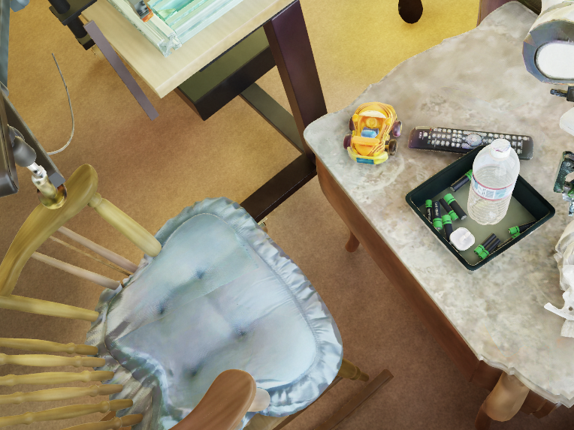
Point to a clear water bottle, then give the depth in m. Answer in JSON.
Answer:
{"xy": [499, 187], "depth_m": 0.811}

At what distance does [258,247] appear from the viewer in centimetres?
113.5

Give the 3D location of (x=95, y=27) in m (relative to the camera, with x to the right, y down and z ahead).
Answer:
(-0.356, -0.349, 1.037)

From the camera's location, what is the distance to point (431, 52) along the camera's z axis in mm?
1129

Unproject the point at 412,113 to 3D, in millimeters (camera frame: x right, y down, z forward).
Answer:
(240, -195, 1070)

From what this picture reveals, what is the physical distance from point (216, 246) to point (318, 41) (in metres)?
1.12

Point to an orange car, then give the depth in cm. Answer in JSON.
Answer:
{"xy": [364, 139], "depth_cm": 99.2}

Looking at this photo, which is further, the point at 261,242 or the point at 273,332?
the point at 261,242

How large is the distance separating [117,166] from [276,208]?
606 millimetres

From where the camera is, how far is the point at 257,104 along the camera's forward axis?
1757 mm

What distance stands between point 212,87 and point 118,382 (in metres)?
0.96

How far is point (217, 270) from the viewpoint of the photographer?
111.9 cm

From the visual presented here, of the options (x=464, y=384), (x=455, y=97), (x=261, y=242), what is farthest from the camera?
(x=464, y=384)

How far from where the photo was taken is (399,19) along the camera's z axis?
6.428 feet

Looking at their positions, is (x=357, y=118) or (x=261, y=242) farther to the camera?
(x=261, y=242)

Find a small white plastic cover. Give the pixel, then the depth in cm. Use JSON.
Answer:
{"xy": [459, 236], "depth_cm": 91.8}

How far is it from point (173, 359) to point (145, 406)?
9.5 centimetres

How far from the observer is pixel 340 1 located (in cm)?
206.1

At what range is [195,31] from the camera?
105.9 cm

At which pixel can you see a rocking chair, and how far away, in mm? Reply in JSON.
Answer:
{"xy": [12, 269], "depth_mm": 984}

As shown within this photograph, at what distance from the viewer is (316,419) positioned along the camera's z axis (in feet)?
4.59
